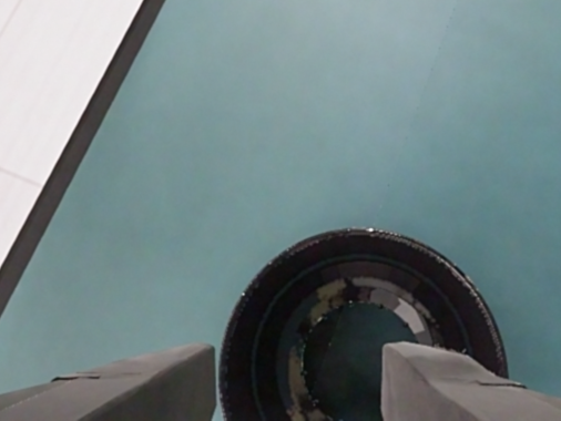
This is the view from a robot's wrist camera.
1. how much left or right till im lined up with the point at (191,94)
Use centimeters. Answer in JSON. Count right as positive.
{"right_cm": -4.9}
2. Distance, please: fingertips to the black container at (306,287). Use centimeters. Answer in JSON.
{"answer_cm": 9.7}
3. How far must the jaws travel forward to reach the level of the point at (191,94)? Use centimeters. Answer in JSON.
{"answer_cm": 15.9}
